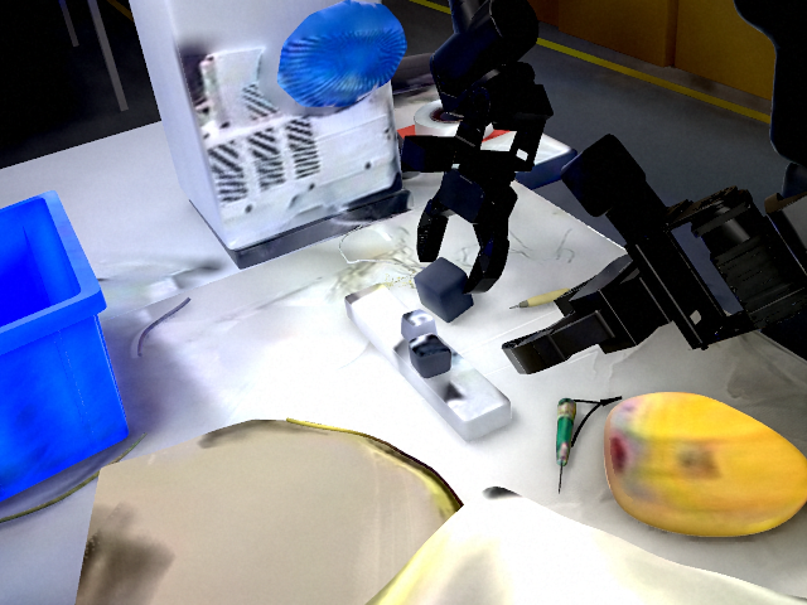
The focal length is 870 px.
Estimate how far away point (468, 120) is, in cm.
100.1
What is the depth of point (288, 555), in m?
0.74
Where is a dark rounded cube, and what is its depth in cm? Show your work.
Position in the image: (449, 288)
Edges: (427, 266), (462, 313)
Size in pixels = √((462 − 427)² + (313 − 266)²) = 59 px
True size ≈ 7.5 cm
Distance = focal length × true size / size in pixels = 870 × 7.5 / 59 = 110.6 cm
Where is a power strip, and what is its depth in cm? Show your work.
Position in the image: (444, 386)
Edges: (406, 379), (446, 342)
Size in pixels = √((446 − 406)² + (379 − 342)²) = 54 px
True size ≈ 6.5 cm
Distance = focal length × true size / size in pixels = 870 × 6.5 / 54 = 104.7 cm
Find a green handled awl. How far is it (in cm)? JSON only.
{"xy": [568, 427], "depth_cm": 90.4}
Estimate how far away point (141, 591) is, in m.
0.70
